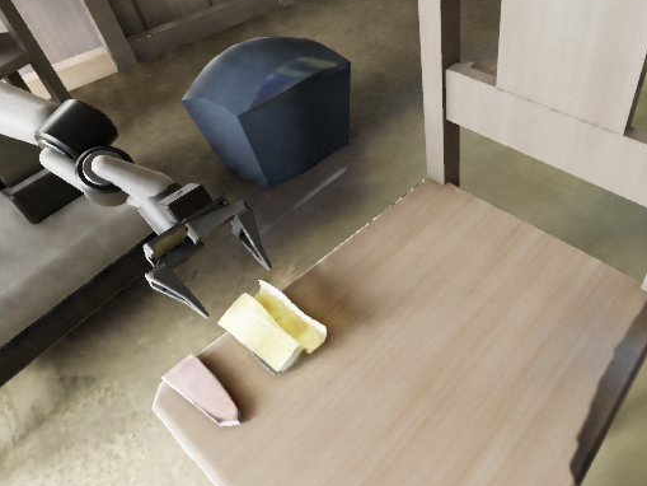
Query: how far away is the dark blue container seen at (x=259, y=124) from the camera in this shot
I need it in cm. Format: JSON
Result: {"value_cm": 132.0}
Query: Distance from camera to point (x=102, y=166) minus distance to point (x=582, y=160): what is it (cm)? Format: JSON
Result: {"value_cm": 8.9}
Query: Estimate the distance between the camera and the wooden chair seen at (x=531, y=381). I need it in cm. Format: JSON
Result: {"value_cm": 51.7}
Query: What's the distance from my viewpoint to the small pink sanding block seen at (x=200, y=386) (cm)? Format: JSON
Result: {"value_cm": 59.0}
Query: what's the real distance the small pink sanding block seen at (x=200, y=386) to the wooden chair seen at (x=531, y=381)
I need it in cm. Format: JSON
Result: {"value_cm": 35.1}
Query: Give me the range from the camera to point (x=543, y=222). I need it in cm. Format: JSON
Result: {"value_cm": 122.3}
Query: I'm wondering how far the dark blue container seen at (x=259, y=124) is from point (x=514, y=52). I need it in cm. Format: JSON
Result: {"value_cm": 89.4}
Query: What's the distance from my viewpoint to point (x=596, y=255) (cm)? Format: JSON
Result: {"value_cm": 112.6}
